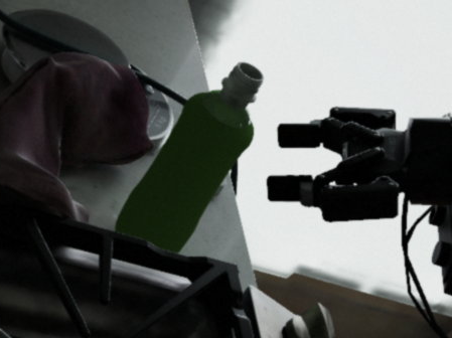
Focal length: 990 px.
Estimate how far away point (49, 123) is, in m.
0.89
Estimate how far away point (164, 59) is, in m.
1.20
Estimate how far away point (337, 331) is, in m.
2.13
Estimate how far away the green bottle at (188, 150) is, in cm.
84.7
